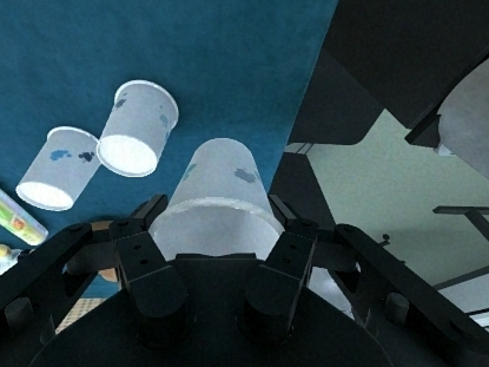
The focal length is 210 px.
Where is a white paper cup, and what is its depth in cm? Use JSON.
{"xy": [59, 187], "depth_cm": 23.0}
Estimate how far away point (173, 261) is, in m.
0.077
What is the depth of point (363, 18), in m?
0.397
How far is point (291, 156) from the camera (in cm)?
79.3
